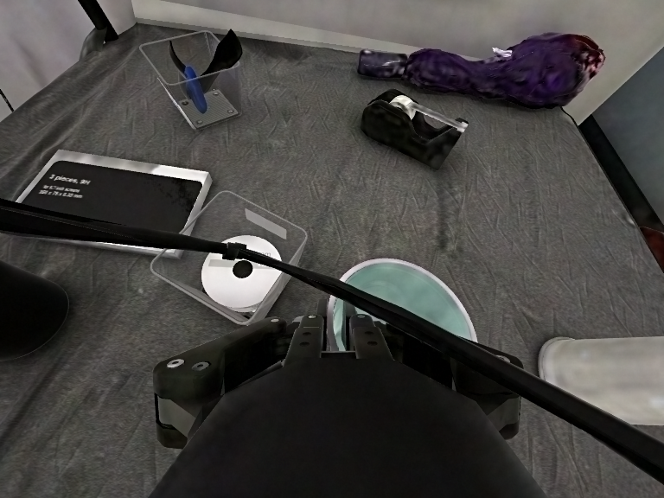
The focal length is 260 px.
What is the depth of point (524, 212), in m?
0.400
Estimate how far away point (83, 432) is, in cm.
22.8
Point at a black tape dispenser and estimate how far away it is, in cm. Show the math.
Location: (399, 130)
Edges: (367, 105), (453, 146)
Size in pixels = √((453 - 367)² + (146 - 105)²) = 95 px
Physical size ≈ 14.0 cm
Distance = focal length × physical size / size in pixels = 260 × 14.0 / 95 = 38.3 cm
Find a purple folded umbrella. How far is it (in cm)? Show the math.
Location: (546, 68)
Edges: (356, 70), (599, 70)
Size in pixels = 599 - 356 = 243 px
Physical size ≈ 43.3 cm
Distance = focal length × physical size / size in pixels = 260 × 43.3 / 243 = 46.3 cm
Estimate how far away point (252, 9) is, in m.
0.508
